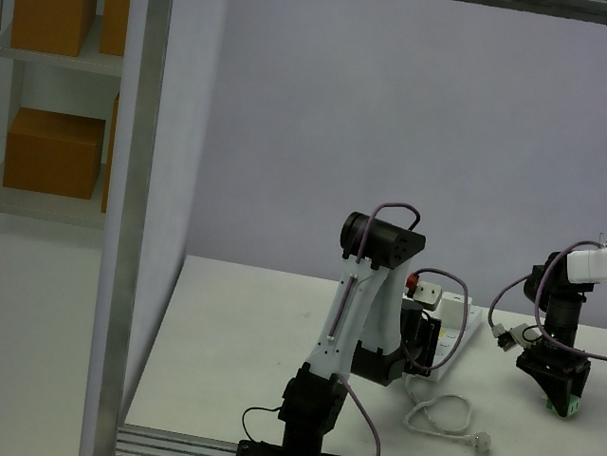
**Question:** Tell me the distance from the viewpoint to the white power cord near (x=481, y=438). Roughly is fine. Use a full sentence.
**Answer:** The white power cord near (x=481, y=438) sits 3.5 m from the camera.

**Question:** Tell me the distance from the viewpoint to the surface at (x=517, y=426). Roughly is fine. Use a full sentence.
**Answer:** The surface at (x=517, y=426) sits 3.6 m from the camera.

**Question:** Tell me the distance from the viewpoint to the surface at (x=303, y=445). Roughly is fine. Use a full sentence.
**Answer:** The surface at (x=303, y=445) sits 3.3 m from the camera.

**Question:** Tell me the distance from the viewpoint to the surface at (x=222, y=287). Roughly is fine. Use a full sentence.
**Answer:** The surface at (x=222, y=287) sits 3.9 m from the camera.

**Question:** Tell me the distance from the viewpoint to the surface at (x=180, y=274). Roughly is fine. Use a full sentence.
**Answer:** The surface at (x=180, y=274) sits 4.0 m from the camera.

**Question:** Tell me the distance from the viewpoint to the surface at (x=237, y=378). Roughly is fine. Use a full sentence.
**Answer:** The surface at (x=237, y=378) sits 3.6 m from the camera.

**Question:** Depth to the surface at (x=276, y=385), please. Roughly is fine. Use a full sentence.
**Answer:** The camera is separated from the surface at (x=276, y=385) by 3.6 m.

